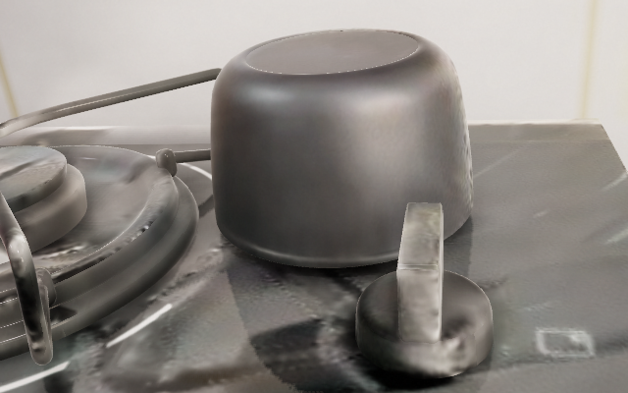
Q: Give me the direct distance from point x=126, y=201 to the stove burner located at x=127, y=235. Use mm.
A: 41 millimeters.
Q: what's the real distance point x=289, y=211 to point x=381, y=78
Use mm.
A: 52 millimeters.
Q: Based on this photo, what's the distance between point x=428, y=272 and point x=16, y=327 in mm?
A: 129 millimeters.
Q: How far back from the lens is the stove burner located at x=127, y=235 in mm?
A: 235 millimeters.
Q: how far between point x=12, y=244 and point x=593, y=391
Use mm.
A: 150 millimeters.
Q: Looking at this photo, what's the depth of point x=16, y=327 in mm?
A: 205 millimeters.
